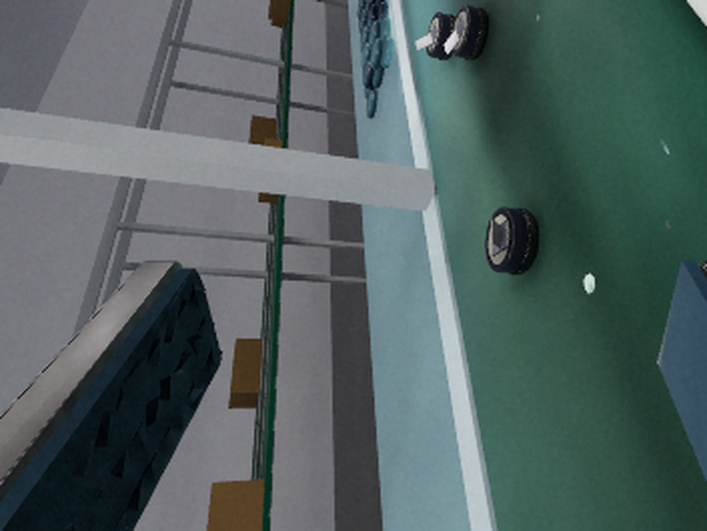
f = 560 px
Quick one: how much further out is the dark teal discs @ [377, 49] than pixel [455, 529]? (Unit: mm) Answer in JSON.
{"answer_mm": 453}
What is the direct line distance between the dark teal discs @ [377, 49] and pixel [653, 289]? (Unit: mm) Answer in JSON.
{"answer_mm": 818}
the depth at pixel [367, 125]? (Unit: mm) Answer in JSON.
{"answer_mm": 1128}
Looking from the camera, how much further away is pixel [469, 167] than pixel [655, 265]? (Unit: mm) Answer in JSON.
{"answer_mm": 290}
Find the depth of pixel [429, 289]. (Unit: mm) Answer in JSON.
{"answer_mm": 667}
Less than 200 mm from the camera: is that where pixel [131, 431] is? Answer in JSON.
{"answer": true}
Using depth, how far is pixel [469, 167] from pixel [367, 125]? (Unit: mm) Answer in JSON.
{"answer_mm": 583}
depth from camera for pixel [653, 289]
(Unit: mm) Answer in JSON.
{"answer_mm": 289}
